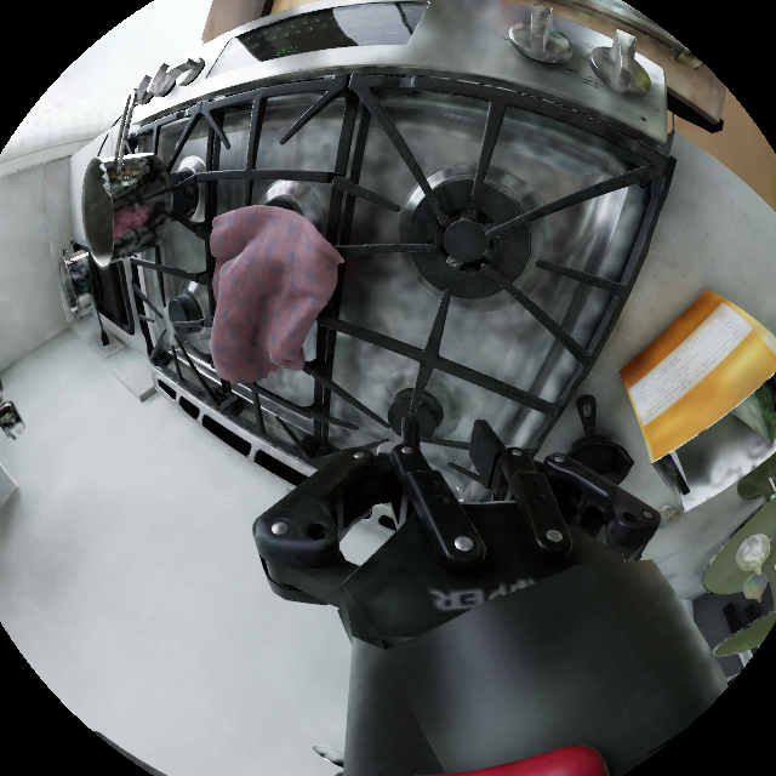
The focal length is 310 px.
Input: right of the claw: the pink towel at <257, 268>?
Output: no
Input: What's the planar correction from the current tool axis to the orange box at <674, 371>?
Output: 21.2 cm right, 3.4 cm up
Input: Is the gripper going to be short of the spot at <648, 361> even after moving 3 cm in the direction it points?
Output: yes
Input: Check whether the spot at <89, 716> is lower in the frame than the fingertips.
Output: yes
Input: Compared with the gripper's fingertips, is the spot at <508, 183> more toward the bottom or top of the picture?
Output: top
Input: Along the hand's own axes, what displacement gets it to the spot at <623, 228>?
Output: 17.4 cm right, 15.1 cm up, 6.5 cm forward
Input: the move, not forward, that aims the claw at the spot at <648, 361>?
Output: 21.7 cm right, 3.4 cm up
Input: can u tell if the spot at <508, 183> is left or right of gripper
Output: right
